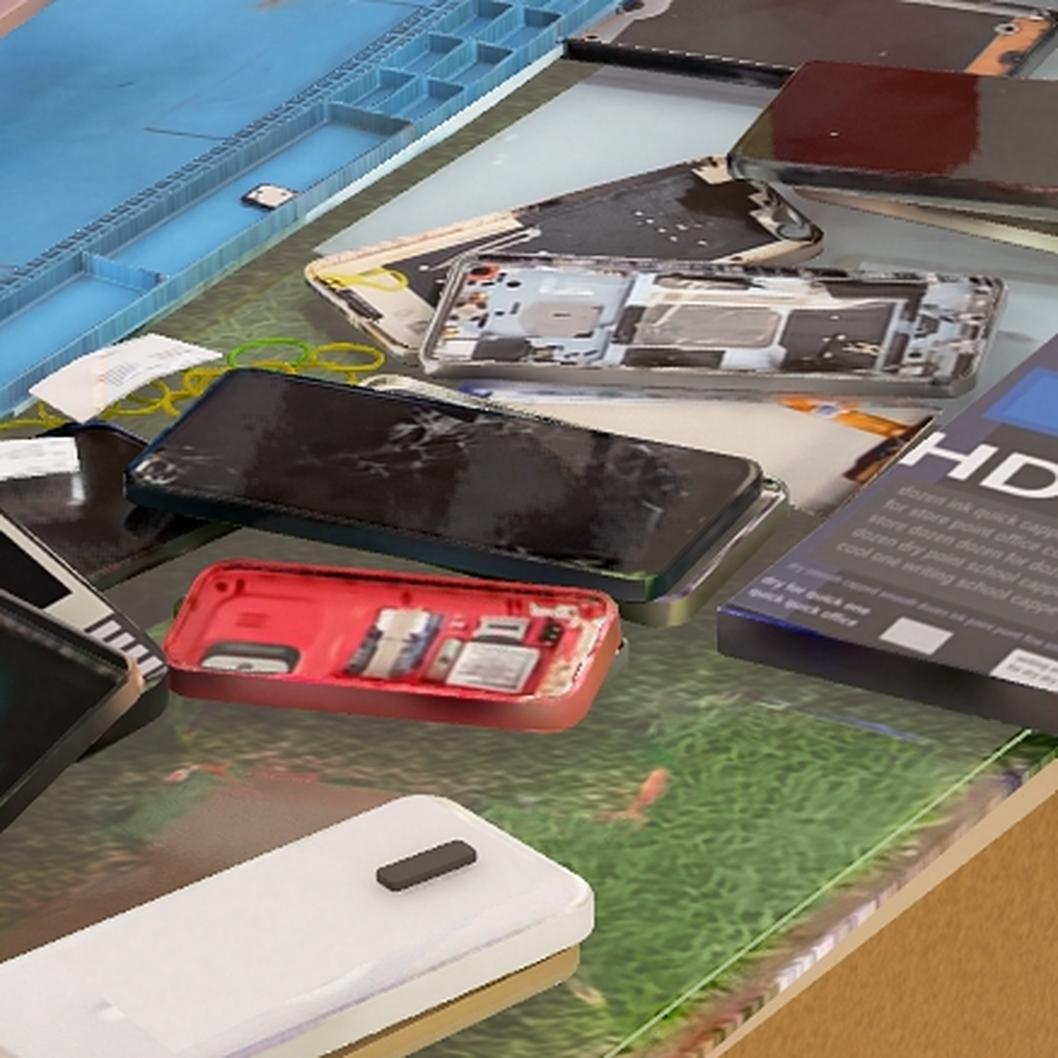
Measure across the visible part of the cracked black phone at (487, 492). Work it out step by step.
Actual size ≈ 16.2 cm
Edges: (159, 432), (719, 536)
Size in pixels = √((719 − 159)² + (536 − 432)²) = 570 px
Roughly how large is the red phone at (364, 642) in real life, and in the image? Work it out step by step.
Actual size ≈ 11.9 cm
Edges: (171, 626), (608, 664)
Size in pixels = √((608 − 171)² + (664 − 626)²) = 439 px
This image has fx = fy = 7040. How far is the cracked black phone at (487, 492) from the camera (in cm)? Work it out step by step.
Distance = focal length × actual size ÷ size in pixels = 7040 × 16.2 ÷ 570 = 200.1 cm
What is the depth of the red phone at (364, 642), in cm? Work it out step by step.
Distance = focal length × actual size ÷ size in pixels = 7040 × 11.9 ÷ 439 = 190.8 cm
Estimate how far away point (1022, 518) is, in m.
1.875
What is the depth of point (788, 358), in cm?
198.1
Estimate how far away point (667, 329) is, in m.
2.002
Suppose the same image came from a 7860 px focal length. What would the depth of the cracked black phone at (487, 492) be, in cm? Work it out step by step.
Distance = focal length × actual size ÷ size in pixels = 7860 × 16.2 ÷ 570 = 223.4 cm
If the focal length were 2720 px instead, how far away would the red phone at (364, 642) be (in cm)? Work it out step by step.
Distance = focal length × actual size ÷ size in pixels = 2720 × 11.9 ÷ 439 = 73.7 cm
